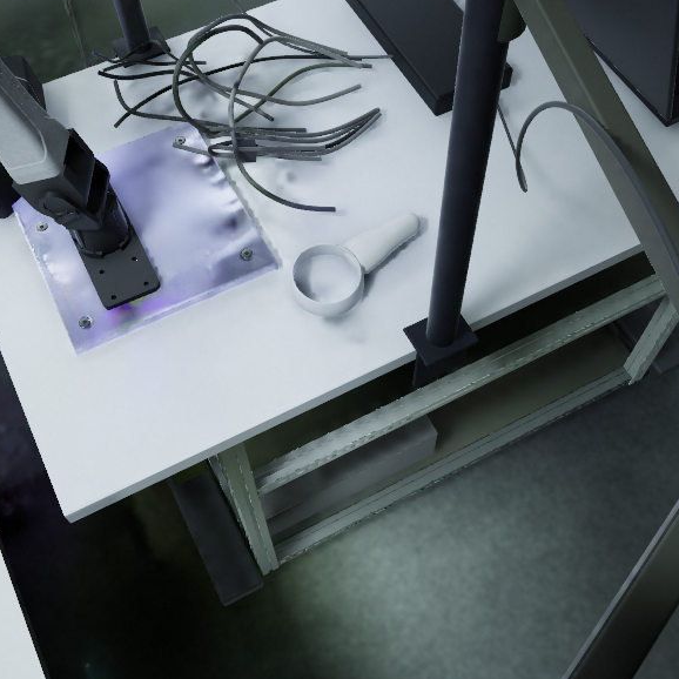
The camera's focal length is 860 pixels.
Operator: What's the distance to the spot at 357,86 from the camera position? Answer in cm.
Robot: 116.5 centimetres
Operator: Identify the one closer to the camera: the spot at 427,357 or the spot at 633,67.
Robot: the spot at 427,357
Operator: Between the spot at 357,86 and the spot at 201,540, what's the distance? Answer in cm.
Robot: 83.8 centimetres
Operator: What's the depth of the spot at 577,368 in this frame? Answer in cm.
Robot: 172.7 centimetres
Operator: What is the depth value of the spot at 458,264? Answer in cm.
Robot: 83.2 centimetres
